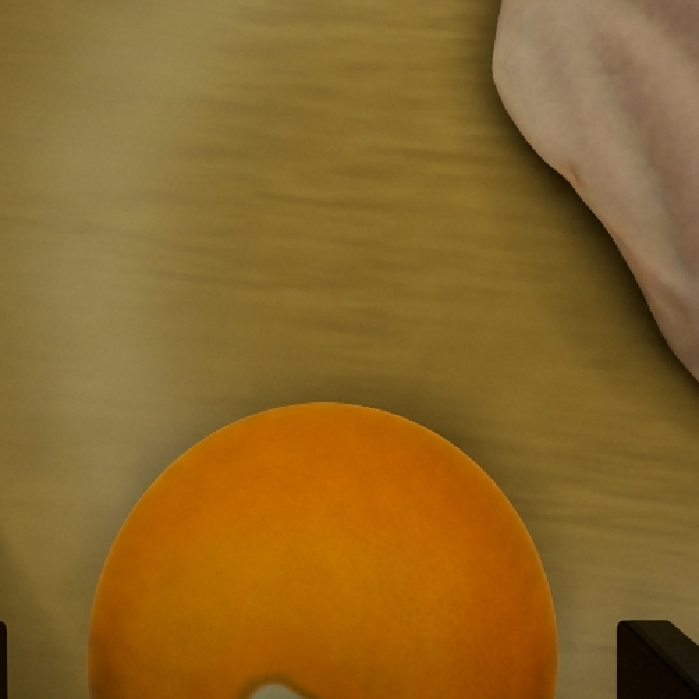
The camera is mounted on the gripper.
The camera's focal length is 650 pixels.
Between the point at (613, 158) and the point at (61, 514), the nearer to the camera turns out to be the point at (613, 158).
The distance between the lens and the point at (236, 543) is 3.3in.
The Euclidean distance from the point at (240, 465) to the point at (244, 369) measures 2.0in.
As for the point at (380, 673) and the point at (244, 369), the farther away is the point at (244, 369).
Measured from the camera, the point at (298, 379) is 5.4in away.
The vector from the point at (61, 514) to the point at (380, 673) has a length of 3.5in.
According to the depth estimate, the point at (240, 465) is 3.6in from the camera.
